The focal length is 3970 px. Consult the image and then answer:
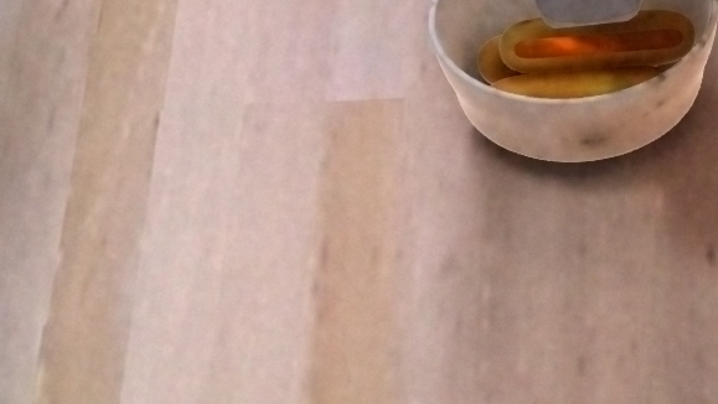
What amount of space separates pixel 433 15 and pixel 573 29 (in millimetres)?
54

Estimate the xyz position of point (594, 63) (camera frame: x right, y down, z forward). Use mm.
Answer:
(91, -53, 1529)

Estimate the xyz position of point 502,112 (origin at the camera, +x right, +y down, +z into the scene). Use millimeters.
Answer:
(54, -34, 1500)

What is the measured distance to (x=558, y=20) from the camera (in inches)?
55.20

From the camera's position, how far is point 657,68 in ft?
5.018

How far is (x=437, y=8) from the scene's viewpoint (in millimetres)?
1537

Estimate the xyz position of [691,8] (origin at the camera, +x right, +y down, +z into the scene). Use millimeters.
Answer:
(130, -76, 1548)

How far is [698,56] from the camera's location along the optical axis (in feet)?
4.926

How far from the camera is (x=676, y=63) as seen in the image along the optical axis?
58.84 inches

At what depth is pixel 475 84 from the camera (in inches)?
59.01

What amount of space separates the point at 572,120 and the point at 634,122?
0.084ft

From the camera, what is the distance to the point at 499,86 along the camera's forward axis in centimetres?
153.1

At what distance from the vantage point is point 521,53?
5.005 feet

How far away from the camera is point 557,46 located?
152.4cm
